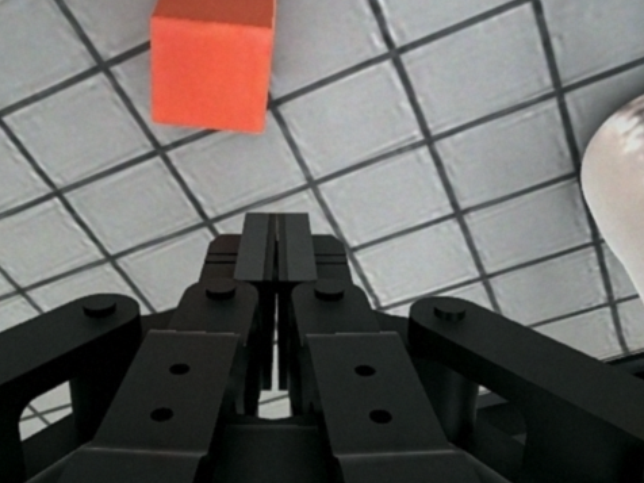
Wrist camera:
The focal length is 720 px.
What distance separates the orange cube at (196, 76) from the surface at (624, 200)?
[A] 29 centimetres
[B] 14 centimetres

[B]

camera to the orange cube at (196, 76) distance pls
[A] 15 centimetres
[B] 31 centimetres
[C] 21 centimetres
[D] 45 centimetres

[C]

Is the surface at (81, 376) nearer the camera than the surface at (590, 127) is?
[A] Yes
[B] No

[A]

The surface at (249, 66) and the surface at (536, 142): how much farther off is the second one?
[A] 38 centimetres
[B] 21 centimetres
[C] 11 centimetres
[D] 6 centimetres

[D]

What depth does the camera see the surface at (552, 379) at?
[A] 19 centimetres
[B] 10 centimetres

[B]

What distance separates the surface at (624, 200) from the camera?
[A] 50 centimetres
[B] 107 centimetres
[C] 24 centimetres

[C]

